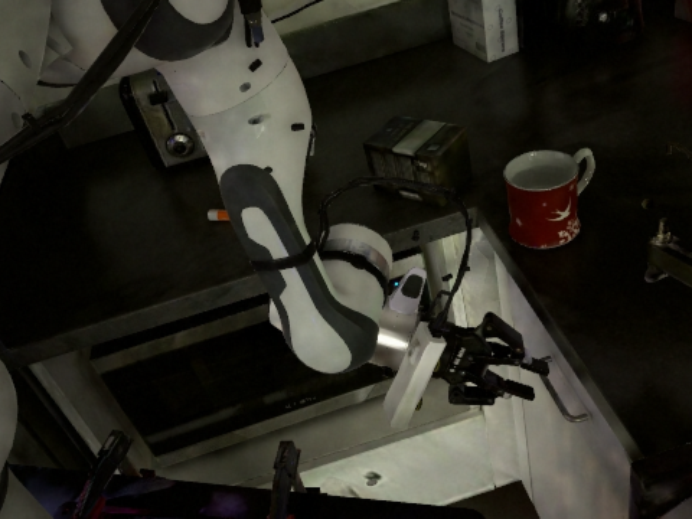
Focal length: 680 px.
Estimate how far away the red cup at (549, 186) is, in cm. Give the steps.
Real size ≈ 12.9 cm
Endpoints: (548, 149), (551, 247)
Apparent size = sqrt((551 - 548)^2 + (247 - 149)^2) = 98 px
Distance = focal length * real size / apparent size = 680 * 12.9 / 98 = 89.5 cm
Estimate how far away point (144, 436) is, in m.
1.298
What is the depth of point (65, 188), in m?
1.325
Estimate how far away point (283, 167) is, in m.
0.618
